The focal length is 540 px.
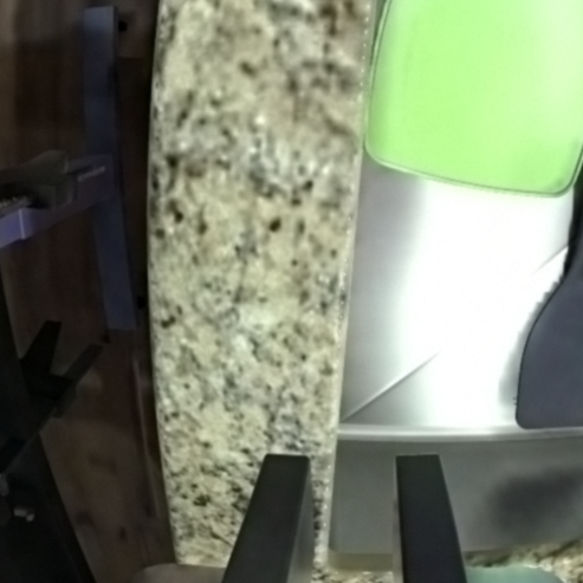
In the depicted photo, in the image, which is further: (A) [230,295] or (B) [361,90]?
(A) [230,295]

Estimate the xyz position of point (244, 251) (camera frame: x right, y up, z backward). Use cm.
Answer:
(-2.0, 1.7, -22.8)

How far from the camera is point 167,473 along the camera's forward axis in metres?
0.277

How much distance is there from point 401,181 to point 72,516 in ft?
5.171

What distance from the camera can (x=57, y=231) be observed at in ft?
3.838

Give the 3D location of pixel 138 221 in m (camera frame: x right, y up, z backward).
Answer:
(-0.335, 0.143, -1.144)

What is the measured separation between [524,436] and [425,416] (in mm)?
91

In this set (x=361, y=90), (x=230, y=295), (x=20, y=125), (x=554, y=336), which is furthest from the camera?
(x=20, y=125)

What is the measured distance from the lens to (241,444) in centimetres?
26.4

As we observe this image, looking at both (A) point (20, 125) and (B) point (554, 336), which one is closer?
(B) point (554, 336)

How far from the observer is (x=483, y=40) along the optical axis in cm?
20.5

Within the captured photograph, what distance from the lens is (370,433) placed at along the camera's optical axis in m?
0.434

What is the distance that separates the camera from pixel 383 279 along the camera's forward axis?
389 millimetres

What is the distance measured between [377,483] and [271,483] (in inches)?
13.07

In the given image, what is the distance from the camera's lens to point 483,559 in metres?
0.300

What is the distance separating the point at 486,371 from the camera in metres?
0.413
